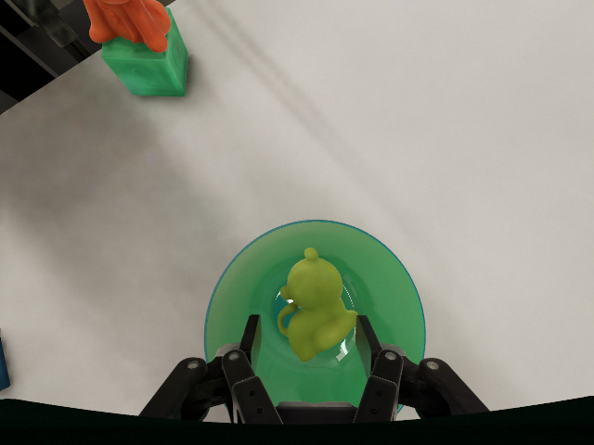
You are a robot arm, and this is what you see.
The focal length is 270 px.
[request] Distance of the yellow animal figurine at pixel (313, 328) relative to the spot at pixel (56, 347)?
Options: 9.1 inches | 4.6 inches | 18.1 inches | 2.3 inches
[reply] 9.1 inches
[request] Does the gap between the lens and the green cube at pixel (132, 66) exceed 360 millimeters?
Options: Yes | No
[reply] No
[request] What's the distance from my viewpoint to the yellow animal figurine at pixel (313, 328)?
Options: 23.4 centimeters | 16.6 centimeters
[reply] 23.4 centimeters
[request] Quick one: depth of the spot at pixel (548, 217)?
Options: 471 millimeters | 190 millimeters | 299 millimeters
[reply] 299 millimeters
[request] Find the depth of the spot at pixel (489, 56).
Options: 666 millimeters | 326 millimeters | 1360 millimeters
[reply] 326 millimeters
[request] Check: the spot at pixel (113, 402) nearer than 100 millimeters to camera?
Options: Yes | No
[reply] No
